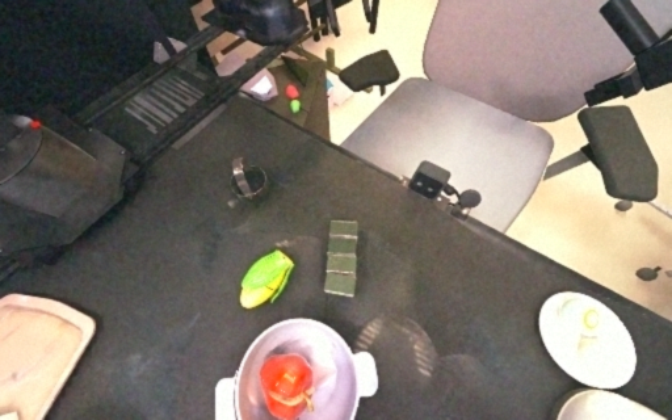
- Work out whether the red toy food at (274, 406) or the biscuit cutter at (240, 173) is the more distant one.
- the biscuit cutter
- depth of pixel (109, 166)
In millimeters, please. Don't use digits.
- three hundred sixty-one millimetres
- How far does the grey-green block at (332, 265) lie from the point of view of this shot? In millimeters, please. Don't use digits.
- two hundred eighty-six millimetres
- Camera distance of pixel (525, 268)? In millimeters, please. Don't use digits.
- three hundred fifteen millimetres
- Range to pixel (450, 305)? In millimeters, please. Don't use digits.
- two hundred ninety-nine millimetres
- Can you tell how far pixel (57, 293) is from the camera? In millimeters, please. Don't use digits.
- three hundred seventeen millimetres
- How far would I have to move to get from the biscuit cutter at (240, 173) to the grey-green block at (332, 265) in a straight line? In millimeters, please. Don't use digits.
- one hundred seventy-two millimetres
